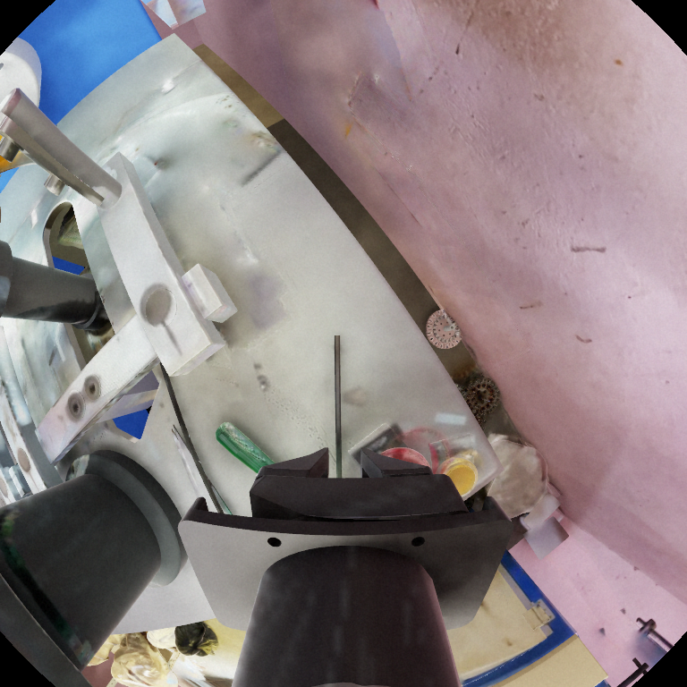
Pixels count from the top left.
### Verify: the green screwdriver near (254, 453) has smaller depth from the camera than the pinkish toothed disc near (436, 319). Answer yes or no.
Yes

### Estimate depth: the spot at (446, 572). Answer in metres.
Estimated at 0.075 metres.

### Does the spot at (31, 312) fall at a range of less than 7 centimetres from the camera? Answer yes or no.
No

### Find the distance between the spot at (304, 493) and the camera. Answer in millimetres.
92 millimetres.

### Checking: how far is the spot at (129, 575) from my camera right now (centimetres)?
That's 12.0 centimetres.

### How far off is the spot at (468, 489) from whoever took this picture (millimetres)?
It's about 179 millimetres away.

